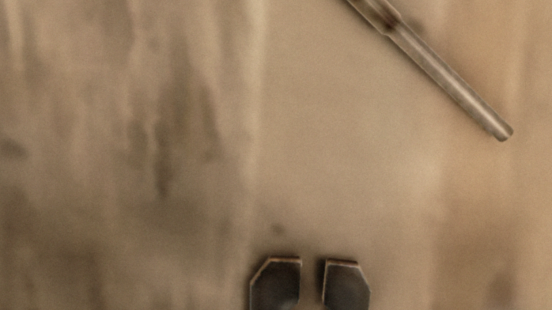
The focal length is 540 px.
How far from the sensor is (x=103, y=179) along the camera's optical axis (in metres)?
0.102

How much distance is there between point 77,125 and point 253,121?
0.032m

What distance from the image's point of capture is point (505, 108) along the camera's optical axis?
9.7 cm

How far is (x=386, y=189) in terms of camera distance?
4.03 inches

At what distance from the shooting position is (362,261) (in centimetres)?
10.8

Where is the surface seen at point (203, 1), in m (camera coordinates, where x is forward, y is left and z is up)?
(0.091, 0.012, 0.026)

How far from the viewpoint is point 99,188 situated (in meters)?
0.103

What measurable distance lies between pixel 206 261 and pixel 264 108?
3.4 centimetres

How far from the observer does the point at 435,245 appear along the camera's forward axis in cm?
10.6

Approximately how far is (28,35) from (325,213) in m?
0.062

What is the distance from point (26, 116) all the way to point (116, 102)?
0.055 ft

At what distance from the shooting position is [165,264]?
10.8 cm

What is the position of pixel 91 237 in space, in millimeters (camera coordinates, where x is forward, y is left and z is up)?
(106, 36, -16)

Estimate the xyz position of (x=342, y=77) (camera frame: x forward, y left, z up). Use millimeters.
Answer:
(95, -12, 14)

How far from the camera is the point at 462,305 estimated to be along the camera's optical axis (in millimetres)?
111

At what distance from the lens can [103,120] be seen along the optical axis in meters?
0.098

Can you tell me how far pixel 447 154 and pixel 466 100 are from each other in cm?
1.2
